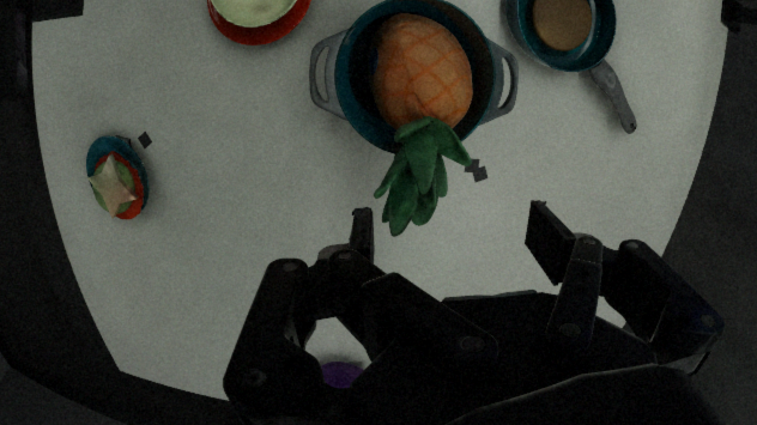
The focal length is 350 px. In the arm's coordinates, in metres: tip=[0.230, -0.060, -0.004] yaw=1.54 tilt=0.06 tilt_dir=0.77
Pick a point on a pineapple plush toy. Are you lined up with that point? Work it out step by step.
Pineapple plush toy: pixel (428, 86)
Spot straight below the gripper: (428, 169)
Offset right in the picture ≈ 0.000 m
Offset up in the picture ≈ 0.054 m
Picture right, in the arm's axes = (cos(yaw), sin(yaw)) = (cos(1.54), sin(1.54)) = (0.031, 1.000)
Picture up, in the arm's axes = (-sin(yaw), cos(yaw)) = (-1.000, 0.031)
Move = offset right * picture right + offset up * picture up = 0.000 * (0.031, 1.000) + 0.054 * (-1.000, 0.031) = (-0.054, 0.002) m
Target = tip + move = (0.230, -0.060) + (-0.054, 0.002) = (0.176, -0.058) m
Distance to move = sqrt((-0.054)^2 + 0.002^2) = 0.054 m
Lined up (within 0.02 m)? 0.054 >= 0.02, so no
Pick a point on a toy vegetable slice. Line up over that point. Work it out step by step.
Toy vegetable slice: pixel (129, 178)
Spot straight below the gripper: (428, 169)
Offset right in the picture ≈ -0.298 m
Offset up in the picture ≈ -0.029 m
Picture right, in the arm's axes = (cos(yaw), sin(yaw)) = (cos(1.54), sin(1.54)) = (0.031, 1.000)
Picture up, in the arm's axes = (-sin(yaw), cos(yaw)) = (-1.000, 0.031)
Move = offset right * picture right + offset up * picture up = -0.298 * (0.031, 1.000) + (-0.029) * (-1.000, 0.031) = (0.020, -0.299) m
Target = tip + move = (0.230, -0.060) + (0.020, -0.299) = (0.250, -0.359) m
Distance to move = sqrt(0.020^2 + (-0.299)^2) = 0.300 m
Already lined up (within 0.02 m)? 0.300 >= 0.02, so no
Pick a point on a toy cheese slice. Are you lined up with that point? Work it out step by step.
Toy cheese slice: pixel (116, 186)
Spot straight below the gripper: (428, 169)
Offset right in the picture ≈ -0.315 m
Offset up in the picture ≈ -0.035 m
Picture right, in the arm's axes = (cos(yaw), sin(yaw)) = (cos(1.54), sin(1.54)) = (0.031, 1.000)
Picture up, in the arm's axes = (-sin(yaw), cos(yaw)) = (-1.000, 0.031)
Move = offset right * picture right + offset up * picture up = -0.315 * (0.031, 1.000) + (-0.035) * (-1.000, 0.031) = (0.025, -0.316) m
Target = tip + move = (0.230, -0.060) + (0.025, -0.316) = (0.255, -0.376) m
Distance to move = sqrt(0.025^2 + (-0.316)^2) = 0.317 m
Lined up (within 0.02 m)? 0.317 >= 0.02, so no
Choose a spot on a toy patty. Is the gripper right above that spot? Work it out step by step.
Toy patty: pixel (556, 11)
Spot straight below the gripper: (428, 169)
Offset right in the picture ≈ 0.137 m
Offset up in the picture ≈ 0.121 m
Picture right, in the arm's axes = (cos(yaw), sin(yaw)) = (cos(1.54), sin(1.54)) = (0.031, 1.000)
Picture up, in the arm's axes = (-sin(yaw), cos(yaw)) = (-1.000, 0.031)
Move = offset right * picture right + offset up * picture up = 0.137 * (0.031, 1.000) + 0.121 * (-1.000, 0.031) = (-0.117, 0.141) m
Target = tip + move = (0.230, -0.060) + (-0.117, 0.141) = (0.113, 0.081) m
Distance to move = sqrt((-0.117)^2 + 0.141^2) = 0.183 m
Lined up (within 0.02 m)? 0.183 >= 0.02, so no
